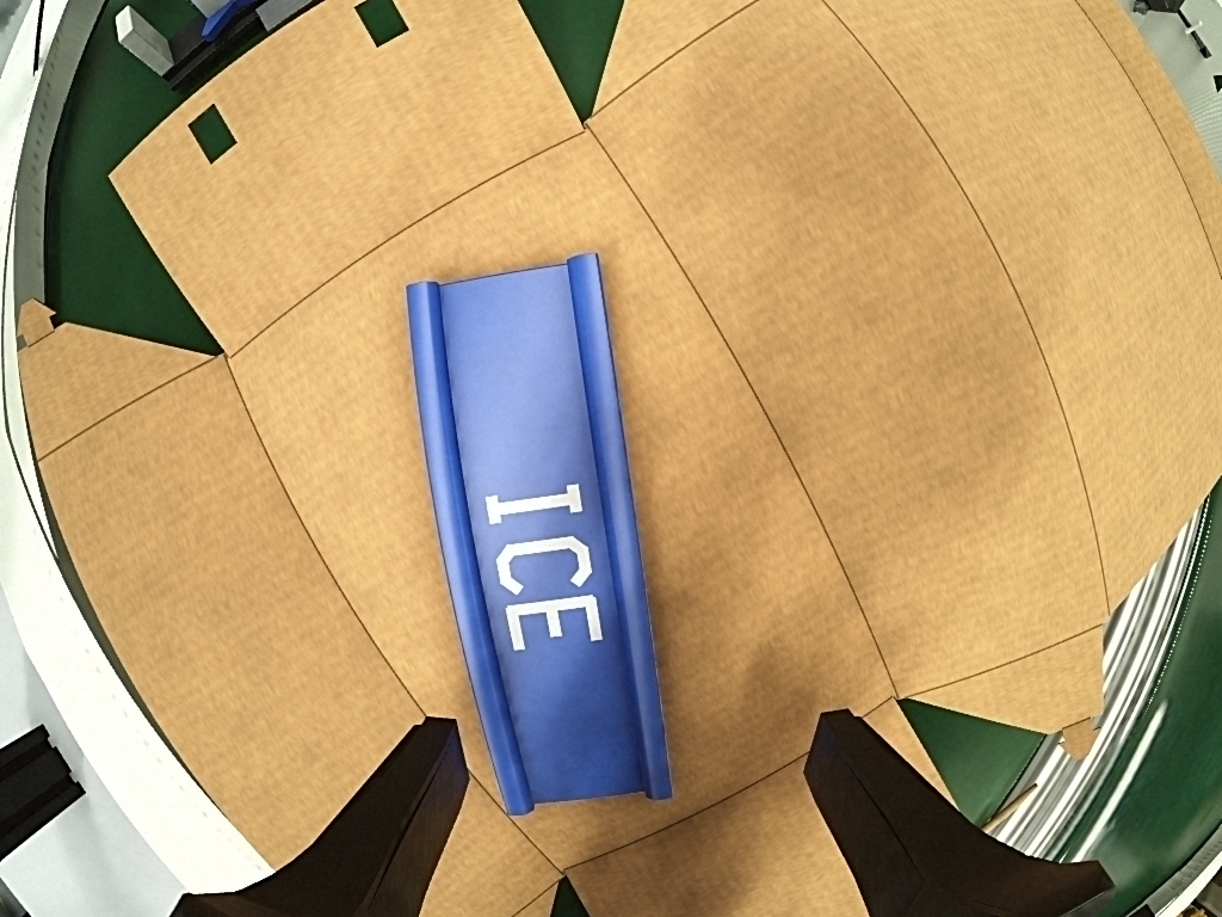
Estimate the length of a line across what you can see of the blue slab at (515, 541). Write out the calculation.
Physical size ≈ 6.2 cm
Opposite edges: (441, 552), (637, 524)
Apparent size = √((637 - 441)² + (552 - 524)²) = 198 px
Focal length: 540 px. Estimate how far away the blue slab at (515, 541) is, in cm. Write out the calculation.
Depth = focal length · physical size / apparent size = 540 · 6.2 / 198 = 16.9 cm
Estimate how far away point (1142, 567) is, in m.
0.137
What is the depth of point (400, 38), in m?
0.134
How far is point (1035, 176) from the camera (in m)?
0.126
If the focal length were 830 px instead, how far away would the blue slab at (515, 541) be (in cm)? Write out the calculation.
Depth = focal length · physical size / apparent size = 830 · 6.2 / 198 = 26.0 cm
